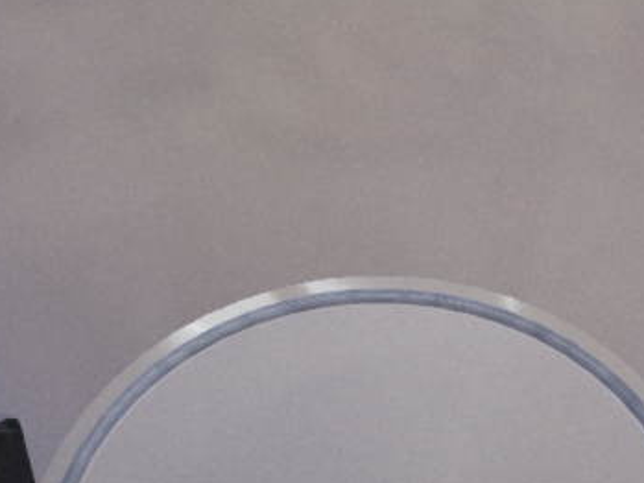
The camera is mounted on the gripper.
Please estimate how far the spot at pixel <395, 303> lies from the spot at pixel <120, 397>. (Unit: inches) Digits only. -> 1.0
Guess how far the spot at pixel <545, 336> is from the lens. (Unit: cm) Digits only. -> 11.9
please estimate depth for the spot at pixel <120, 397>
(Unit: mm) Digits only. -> 116
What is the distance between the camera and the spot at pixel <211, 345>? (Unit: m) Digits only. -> 0.121
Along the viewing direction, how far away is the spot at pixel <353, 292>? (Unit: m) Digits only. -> 0.123
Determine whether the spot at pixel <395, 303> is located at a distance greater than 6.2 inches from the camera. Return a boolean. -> false
